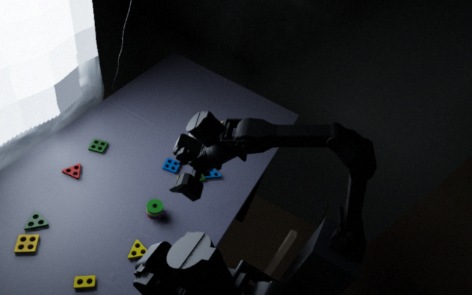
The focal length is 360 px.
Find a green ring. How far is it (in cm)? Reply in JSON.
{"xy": [157, 206], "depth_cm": 97.0}
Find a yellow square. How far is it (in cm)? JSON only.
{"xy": [18, 244], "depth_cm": 83.8}
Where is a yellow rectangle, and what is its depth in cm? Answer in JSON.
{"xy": [84, 283], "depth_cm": 81.3}
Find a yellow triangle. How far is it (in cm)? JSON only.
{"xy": [136, 242], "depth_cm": 90.5}
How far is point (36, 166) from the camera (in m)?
1.00
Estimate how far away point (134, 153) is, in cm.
110.8
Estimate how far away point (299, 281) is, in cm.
113.0
